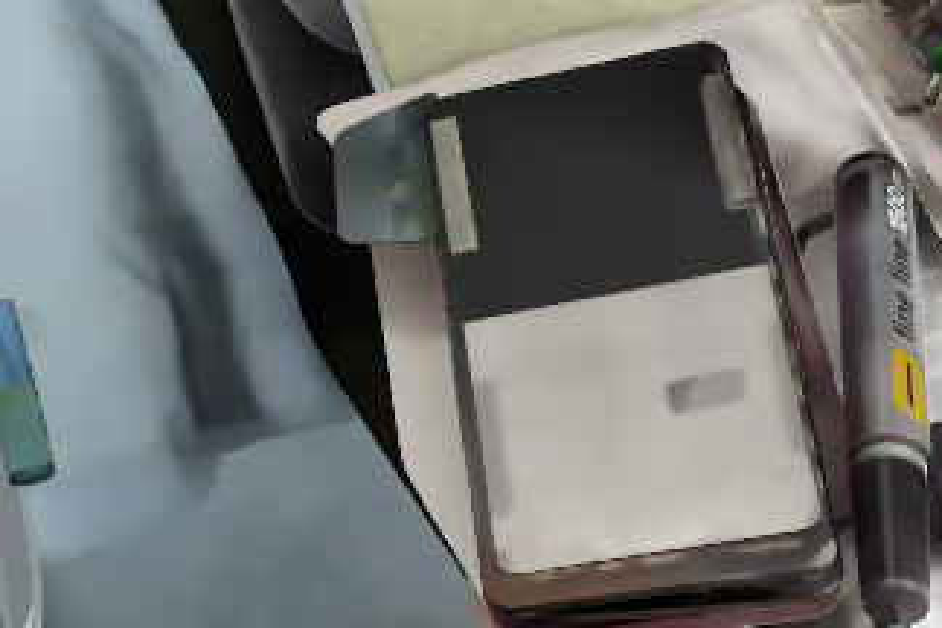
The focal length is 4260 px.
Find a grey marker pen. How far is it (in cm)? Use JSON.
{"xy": [885, 332], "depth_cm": 99.8}
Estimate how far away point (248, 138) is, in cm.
153.4
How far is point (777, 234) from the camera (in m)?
1.044
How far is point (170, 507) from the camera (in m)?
1.409
